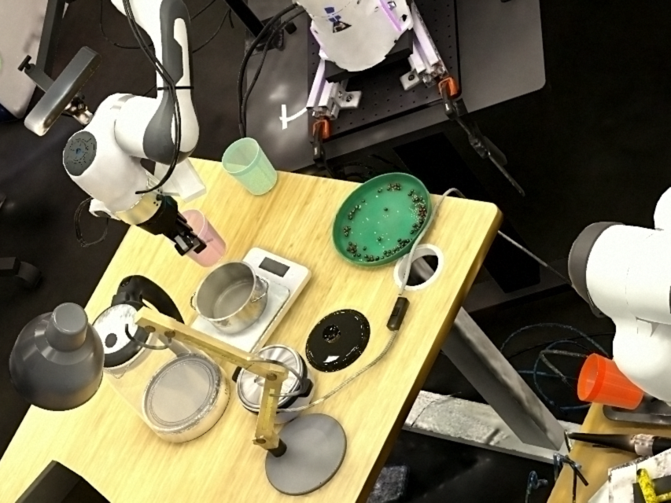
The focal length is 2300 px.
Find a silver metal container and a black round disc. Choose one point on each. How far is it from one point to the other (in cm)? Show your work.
Silver metal container: pixel (217, 293), depth ≈ 397.2 cm
Black round disc: pixel (329, 354), depth ≈ 379.8 cm
Gap across the image ≈ 21.3 cm
Depth gap = 397.2 - 379.8 = 17.4 cm
Total distance = sqrt(gap across the image^2 + depth gap^2) = sqrt(21.3^2 + 17.4^2) = 27.5 cm
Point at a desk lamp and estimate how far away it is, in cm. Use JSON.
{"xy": [293, 462], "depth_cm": 371.5}
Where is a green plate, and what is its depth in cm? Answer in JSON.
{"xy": [364, 223], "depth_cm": 393.8}
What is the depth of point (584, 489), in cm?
351.6
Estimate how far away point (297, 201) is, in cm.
405.4
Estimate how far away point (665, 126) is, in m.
4.797
